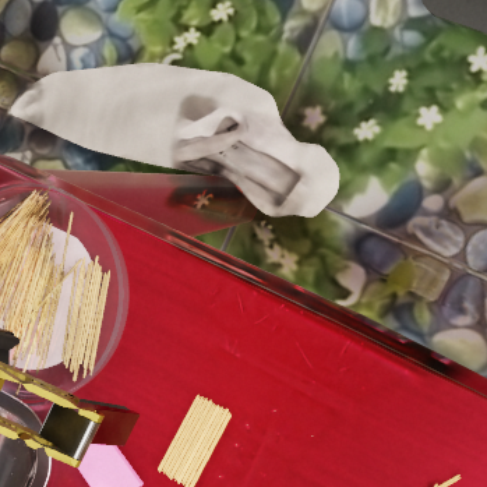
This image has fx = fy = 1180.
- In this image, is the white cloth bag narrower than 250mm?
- Yes
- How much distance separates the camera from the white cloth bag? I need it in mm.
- 1164mm
